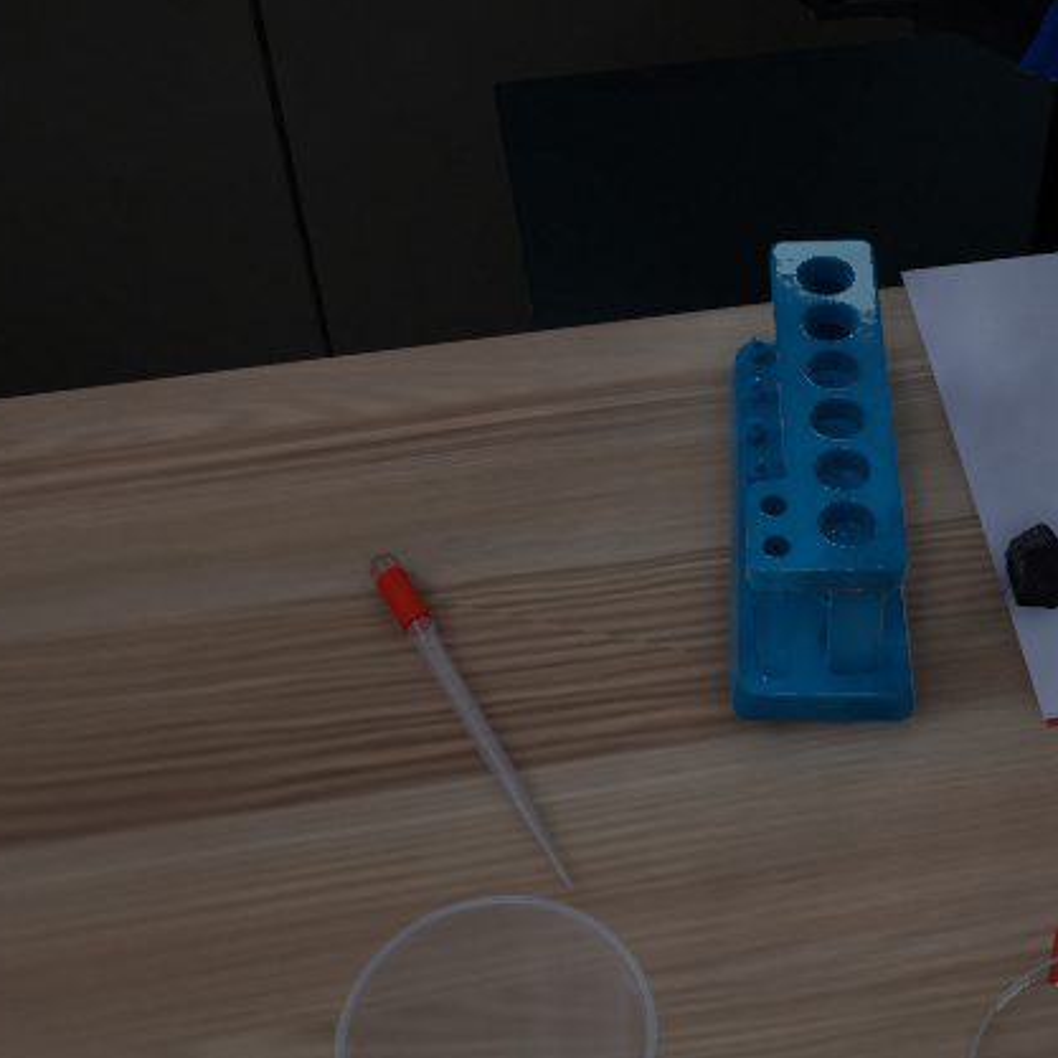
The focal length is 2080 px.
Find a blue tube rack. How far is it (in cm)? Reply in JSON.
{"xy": [800, 404], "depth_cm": 67.2}
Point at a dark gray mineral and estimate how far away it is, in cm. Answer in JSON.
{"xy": [1031, 554], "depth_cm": 69.8}
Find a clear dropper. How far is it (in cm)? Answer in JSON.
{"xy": [465, 709], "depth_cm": 66.7}
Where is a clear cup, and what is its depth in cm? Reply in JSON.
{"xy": [521, 1028], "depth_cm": 56.8}
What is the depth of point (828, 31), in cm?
146.4
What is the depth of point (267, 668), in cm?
68.7
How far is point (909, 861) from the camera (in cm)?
64.2
